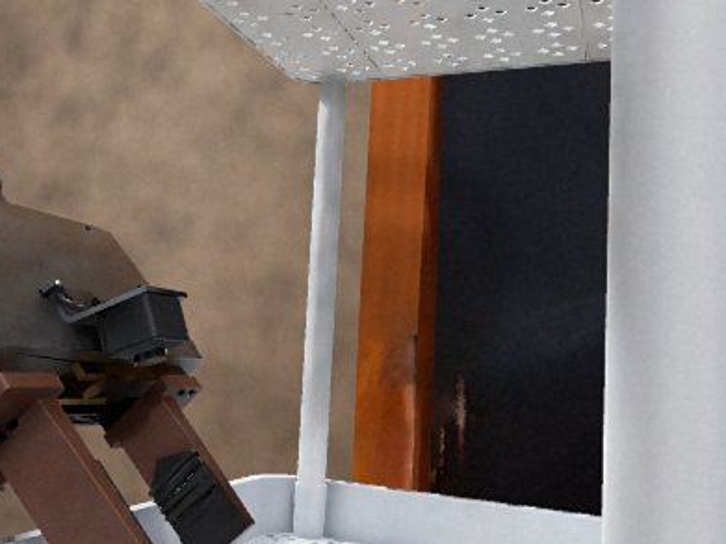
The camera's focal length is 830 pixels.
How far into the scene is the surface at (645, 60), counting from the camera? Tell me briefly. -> Around 12.0 cm.
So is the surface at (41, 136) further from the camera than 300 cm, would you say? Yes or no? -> No
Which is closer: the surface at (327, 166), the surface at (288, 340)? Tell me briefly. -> The surface at (327, 166), I think.
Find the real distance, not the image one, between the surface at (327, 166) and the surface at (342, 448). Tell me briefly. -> My estimate is 122.8 cm.
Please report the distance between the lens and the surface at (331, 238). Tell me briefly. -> The camera is 49.4 cm from the surface at (331, 238).
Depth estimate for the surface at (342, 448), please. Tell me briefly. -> Close to 165.5 cm.
